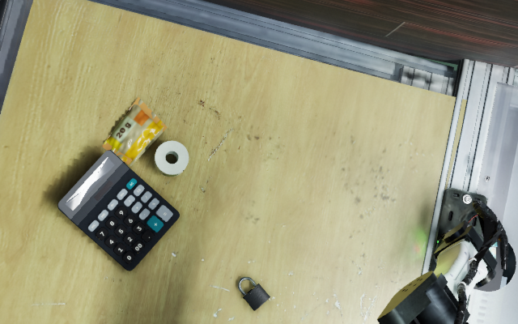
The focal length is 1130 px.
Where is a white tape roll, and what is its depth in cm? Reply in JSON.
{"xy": [178, 168], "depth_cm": 172.2}
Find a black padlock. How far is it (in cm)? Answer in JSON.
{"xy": [257, 300], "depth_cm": 173.1}
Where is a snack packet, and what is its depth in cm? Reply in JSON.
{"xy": [142, 124], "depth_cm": 173.7}
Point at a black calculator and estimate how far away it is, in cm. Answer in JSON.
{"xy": [110, 189], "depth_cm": 171.6}
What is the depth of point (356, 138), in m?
1.802
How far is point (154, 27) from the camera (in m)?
1.772
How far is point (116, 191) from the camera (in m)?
1.718
